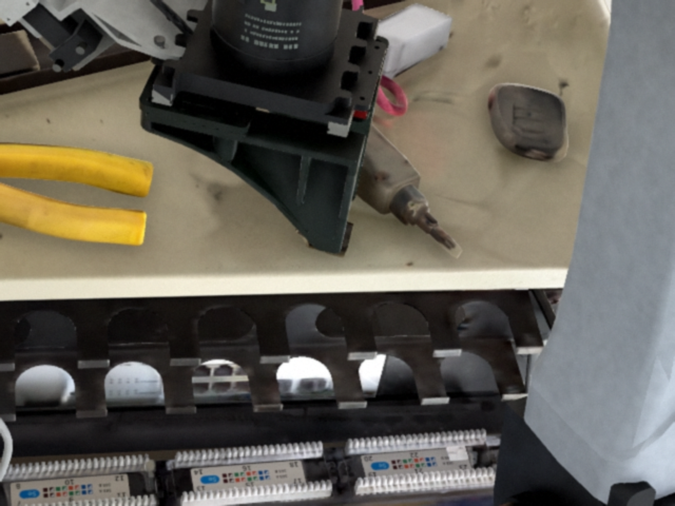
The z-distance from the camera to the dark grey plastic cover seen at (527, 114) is 814 millimetres.
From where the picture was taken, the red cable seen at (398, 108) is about 785 millimetres away.
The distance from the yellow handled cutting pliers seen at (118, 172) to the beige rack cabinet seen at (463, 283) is 184 millimetres.
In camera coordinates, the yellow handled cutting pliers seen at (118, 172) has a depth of 729 millimetres.
